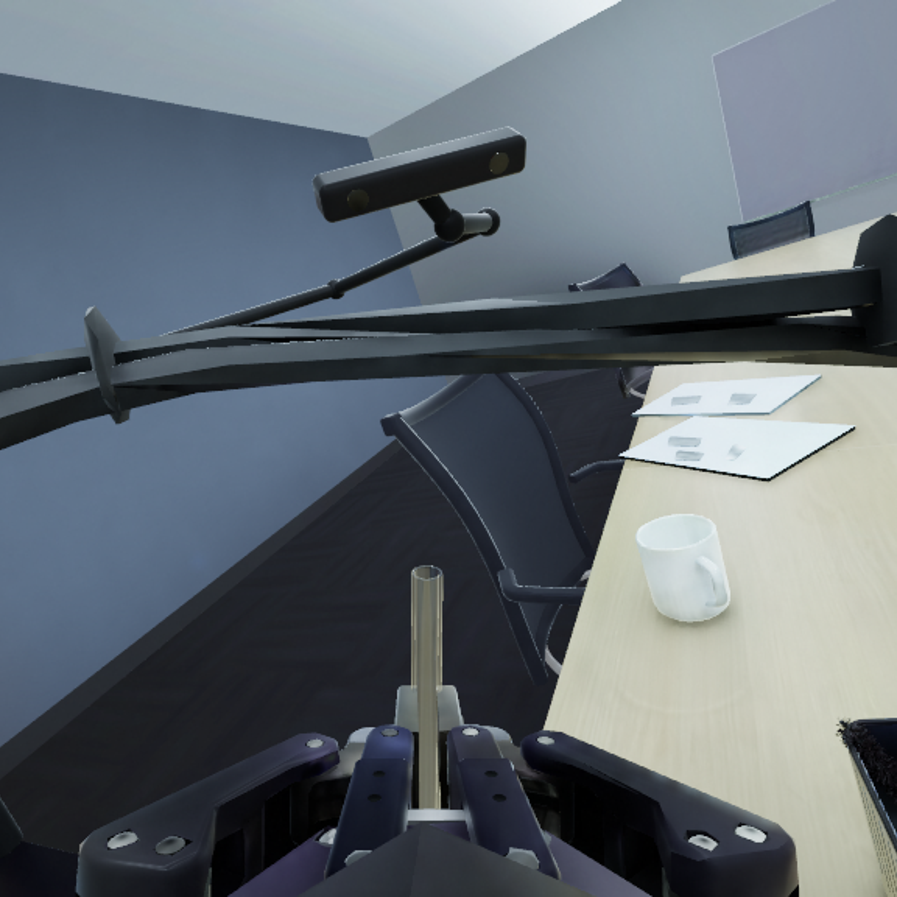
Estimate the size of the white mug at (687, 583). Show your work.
True size: about 11.3 cm
Edges: (671, 515), (697, 621)
Apparent size = sqrt((697 - 671)^2 + (621 - 515)^2) = 109 px
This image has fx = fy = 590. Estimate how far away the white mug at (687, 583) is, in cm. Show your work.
Depth = focal length * true size / apparent size = 590 * 11.3 / 109 = 61.2 cm
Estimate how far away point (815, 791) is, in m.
0.41
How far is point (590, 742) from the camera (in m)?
0.51
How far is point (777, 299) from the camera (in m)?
0.05
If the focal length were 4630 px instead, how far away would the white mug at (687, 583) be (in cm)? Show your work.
Depth = focal length * true size / apparent size = 4630 * 11.3 / 109 = 480.0 cm
